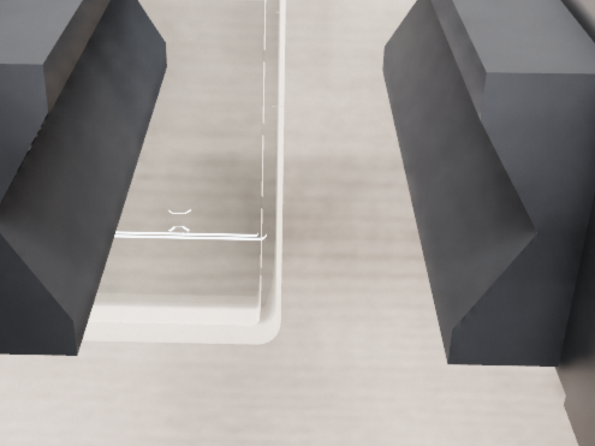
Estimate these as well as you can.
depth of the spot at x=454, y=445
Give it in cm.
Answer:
About 14.7 centimetres from the camera.
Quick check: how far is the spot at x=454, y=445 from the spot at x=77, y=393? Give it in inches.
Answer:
Just about 2.3 inches.
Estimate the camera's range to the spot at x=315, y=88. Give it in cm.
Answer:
That's 14.9 centimetres.
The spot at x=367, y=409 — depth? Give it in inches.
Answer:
It's about 5.8 inches away.
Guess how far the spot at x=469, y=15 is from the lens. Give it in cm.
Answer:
Maybe 6.4 centimetres.
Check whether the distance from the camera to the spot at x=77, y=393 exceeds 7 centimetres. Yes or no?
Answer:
Yes.
